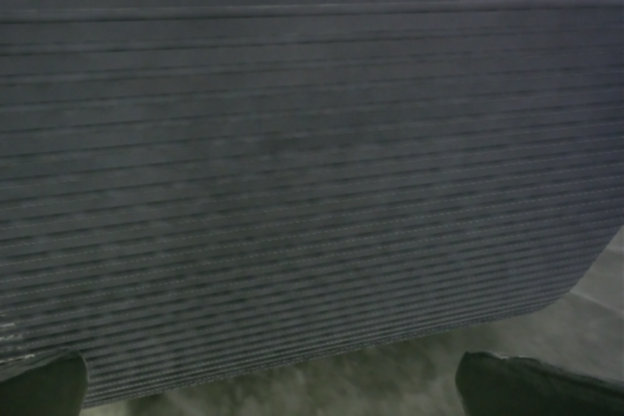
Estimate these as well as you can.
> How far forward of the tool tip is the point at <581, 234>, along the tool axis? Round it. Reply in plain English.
Measured along the approach axis, the fingertips are short of the point at <581, 234> by 5 cm.
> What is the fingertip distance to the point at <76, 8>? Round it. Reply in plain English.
Straight-line range from the fingertips to the point at <76, 8>: 8 cm.
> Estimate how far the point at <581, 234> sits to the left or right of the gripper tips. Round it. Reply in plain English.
Lining my fingers up with the point at <581, 234> takes a sideways move of 11 cm right.
